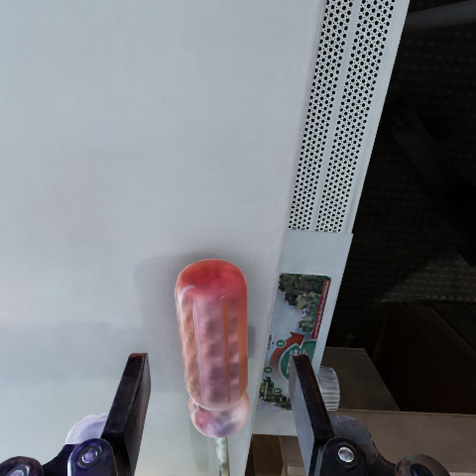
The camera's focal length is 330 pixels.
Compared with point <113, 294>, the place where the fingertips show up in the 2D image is lower.
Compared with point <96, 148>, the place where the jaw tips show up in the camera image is lower.
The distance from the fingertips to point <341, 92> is 238 mm.
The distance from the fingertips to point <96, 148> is 101 mm.
